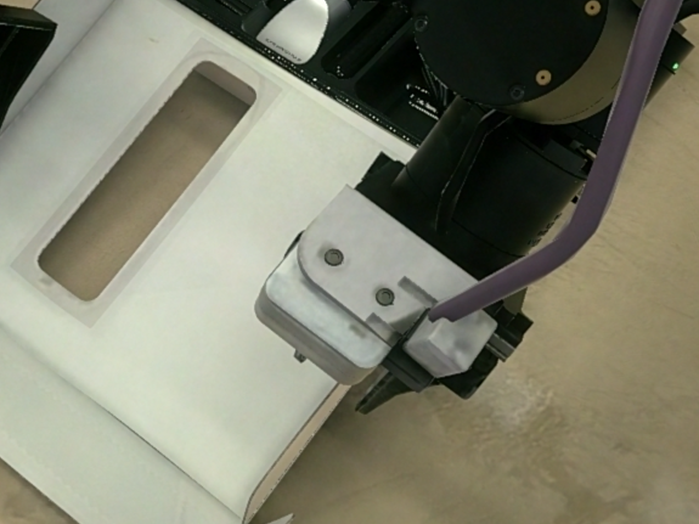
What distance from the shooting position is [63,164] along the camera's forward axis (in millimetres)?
582

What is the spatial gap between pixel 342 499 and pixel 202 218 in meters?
0.168

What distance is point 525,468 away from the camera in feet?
1.743

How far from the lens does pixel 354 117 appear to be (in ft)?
1.844

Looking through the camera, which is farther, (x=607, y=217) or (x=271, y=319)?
(x=607, y=217)

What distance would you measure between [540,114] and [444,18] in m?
0.042

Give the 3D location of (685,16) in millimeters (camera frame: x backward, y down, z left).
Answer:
(-311, -74, -101)

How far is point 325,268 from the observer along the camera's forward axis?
0.987ft

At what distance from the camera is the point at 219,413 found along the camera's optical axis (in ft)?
1.706

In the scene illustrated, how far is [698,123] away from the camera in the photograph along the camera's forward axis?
0.633 meters

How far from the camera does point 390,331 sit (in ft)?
0.988

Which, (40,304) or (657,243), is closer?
(40,304)

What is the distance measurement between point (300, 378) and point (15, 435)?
14.5cm

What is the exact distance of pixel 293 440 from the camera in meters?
0.456

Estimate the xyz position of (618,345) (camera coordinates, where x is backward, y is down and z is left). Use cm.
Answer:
(-56.3, 4.6, -14.8)

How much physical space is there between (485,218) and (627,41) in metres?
0.085

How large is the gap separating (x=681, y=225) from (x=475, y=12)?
1.153 ft

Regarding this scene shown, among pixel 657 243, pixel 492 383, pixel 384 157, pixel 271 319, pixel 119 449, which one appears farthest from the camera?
pixel 657 243

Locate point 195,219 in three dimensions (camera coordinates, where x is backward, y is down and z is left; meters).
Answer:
(-0.558, -0.023, 0.084)

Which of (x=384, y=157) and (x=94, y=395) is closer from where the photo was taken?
(x=384, y=157)

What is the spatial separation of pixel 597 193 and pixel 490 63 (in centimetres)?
7.0

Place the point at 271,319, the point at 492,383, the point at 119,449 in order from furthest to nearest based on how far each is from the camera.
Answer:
the point at 492,383 → the point at 119,449 → the point at 271,319

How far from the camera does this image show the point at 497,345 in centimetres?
35.5
